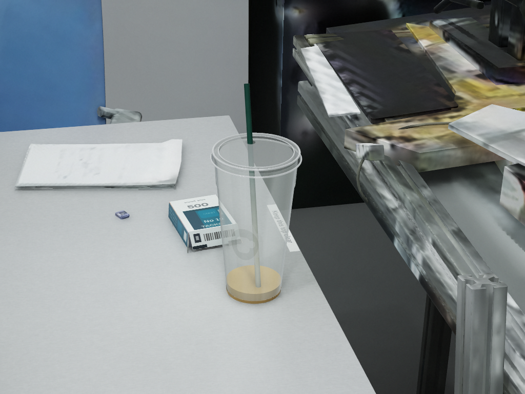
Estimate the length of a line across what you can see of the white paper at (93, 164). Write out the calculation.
Physical span ≈ 21.7 cm
Edge pixels: (22, 166), (180, 163)
Apparent span = √((180 - 22)² + (166 - 163)²) = 158 px
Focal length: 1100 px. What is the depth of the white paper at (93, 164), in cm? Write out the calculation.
Depth = focal length × physical span / apparent span = 1100 × 21.7 / 158 = 151.1 cm
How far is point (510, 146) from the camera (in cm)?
138.3
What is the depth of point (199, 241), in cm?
132.2
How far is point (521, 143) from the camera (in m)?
1.392
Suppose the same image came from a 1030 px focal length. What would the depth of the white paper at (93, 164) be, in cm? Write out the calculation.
Depth = focal length × physical span / apparent span = 1030 × 21.7 / 158 = 141.5 cm
